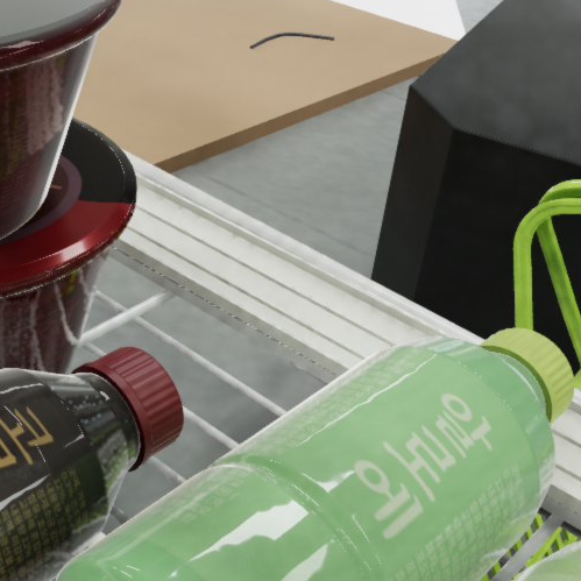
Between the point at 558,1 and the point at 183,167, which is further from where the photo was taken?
the point at 183,167

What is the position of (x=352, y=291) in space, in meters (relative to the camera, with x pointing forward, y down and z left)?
(0.380, 0.000, -0.023)

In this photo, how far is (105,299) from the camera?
1.236 ft

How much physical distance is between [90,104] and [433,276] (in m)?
0.609

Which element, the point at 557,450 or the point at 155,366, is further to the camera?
the point at 557,450

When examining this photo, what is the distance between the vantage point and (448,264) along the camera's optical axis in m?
0.913

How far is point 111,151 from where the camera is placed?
12.83 inches

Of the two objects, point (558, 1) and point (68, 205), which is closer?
point (68, 205)

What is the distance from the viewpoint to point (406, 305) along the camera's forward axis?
388 millimetres

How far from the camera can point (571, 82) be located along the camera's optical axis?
961 mm

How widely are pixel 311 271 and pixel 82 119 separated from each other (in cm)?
96.7

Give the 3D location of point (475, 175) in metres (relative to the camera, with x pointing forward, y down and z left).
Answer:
(0.862, -0.095, -0.153)

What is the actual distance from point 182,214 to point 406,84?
3.943ft

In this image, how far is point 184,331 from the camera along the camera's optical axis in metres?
0.987

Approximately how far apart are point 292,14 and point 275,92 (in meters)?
0.326

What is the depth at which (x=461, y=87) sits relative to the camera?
0.921 meters

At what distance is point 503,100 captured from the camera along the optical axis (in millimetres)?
907
